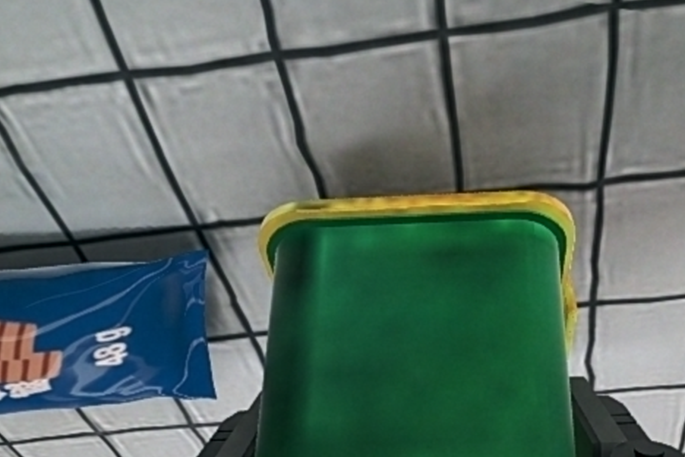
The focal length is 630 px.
the blue snack bag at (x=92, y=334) lateral side vs the fingertips = Left
forward fingertip travel left to the blue snack bag = 0.020 m
